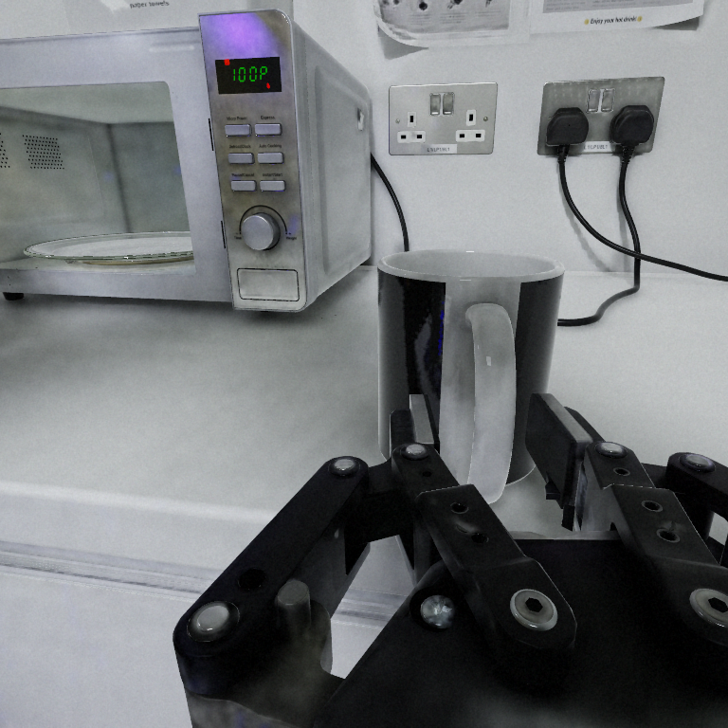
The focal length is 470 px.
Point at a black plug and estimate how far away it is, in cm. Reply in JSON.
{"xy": [573, 122], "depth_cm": 59.6}
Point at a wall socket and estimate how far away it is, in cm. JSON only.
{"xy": [443, 139], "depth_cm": 64.9}
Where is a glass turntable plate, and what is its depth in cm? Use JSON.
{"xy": [103, 251], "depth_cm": 56.9}
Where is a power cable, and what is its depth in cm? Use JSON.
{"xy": [633, 290], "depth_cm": 55.7}
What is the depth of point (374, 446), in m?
0.242
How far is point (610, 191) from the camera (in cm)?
63.9
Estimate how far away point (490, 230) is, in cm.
68.3
